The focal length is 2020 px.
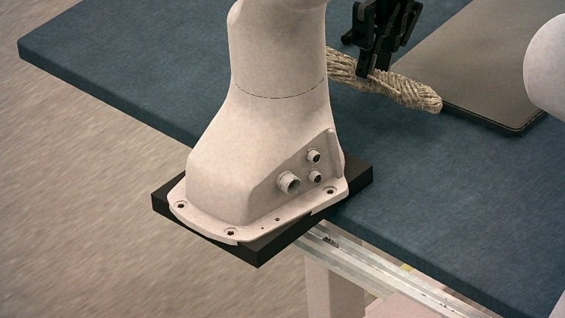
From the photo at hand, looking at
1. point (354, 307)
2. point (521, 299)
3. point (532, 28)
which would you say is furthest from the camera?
point (354, 307)

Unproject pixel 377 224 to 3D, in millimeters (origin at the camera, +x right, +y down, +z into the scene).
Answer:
(111, 76, 2350)

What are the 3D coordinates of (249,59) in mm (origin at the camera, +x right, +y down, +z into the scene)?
(-37, -112, 2261)

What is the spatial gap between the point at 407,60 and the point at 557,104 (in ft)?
2.16

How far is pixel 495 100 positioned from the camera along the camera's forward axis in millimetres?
2501

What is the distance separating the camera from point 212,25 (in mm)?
2699

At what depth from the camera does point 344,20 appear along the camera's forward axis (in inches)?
105.91

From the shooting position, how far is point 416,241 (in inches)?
91.36

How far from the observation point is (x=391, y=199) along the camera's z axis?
238.5 centimetres

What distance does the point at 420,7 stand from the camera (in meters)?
2.52

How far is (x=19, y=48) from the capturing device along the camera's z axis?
2.70 metres

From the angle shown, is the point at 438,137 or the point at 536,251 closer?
the point at 536,251

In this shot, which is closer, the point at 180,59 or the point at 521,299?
the point at 521,299

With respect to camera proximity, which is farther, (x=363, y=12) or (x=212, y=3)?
(x=212, y=3)

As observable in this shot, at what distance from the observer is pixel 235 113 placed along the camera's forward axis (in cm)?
231.8

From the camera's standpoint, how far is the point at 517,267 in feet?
7.46

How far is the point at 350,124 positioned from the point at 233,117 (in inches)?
9.25

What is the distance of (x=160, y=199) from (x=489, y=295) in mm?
406

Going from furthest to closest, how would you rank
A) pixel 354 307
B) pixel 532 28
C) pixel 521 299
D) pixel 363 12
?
pixel 354 307
pixel 532 28
pixel 363 12
pixel 521 299

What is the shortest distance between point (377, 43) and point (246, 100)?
0.755 feet

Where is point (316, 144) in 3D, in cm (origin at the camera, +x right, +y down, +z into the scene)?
(3.9, -1.6, 232.4)

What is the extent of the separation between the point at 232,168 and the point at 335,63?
0.873 ft

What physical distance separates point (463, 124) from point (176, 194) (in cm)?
37.9
